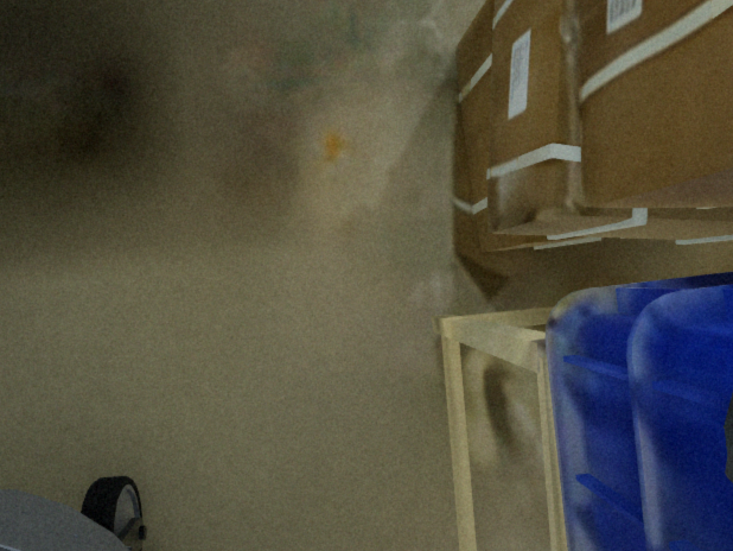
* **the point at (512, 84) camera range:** 74.1cm
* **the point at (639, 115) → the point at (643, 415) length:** 24.2cm
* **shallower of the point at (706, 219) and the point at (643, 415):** the point at (643, 415)
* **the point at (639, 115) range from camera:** 50.3cm
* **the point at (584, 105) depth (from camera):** 60.5cm
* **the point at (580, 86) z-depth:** 61.4cm
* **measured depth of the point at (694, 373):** 34.7cm
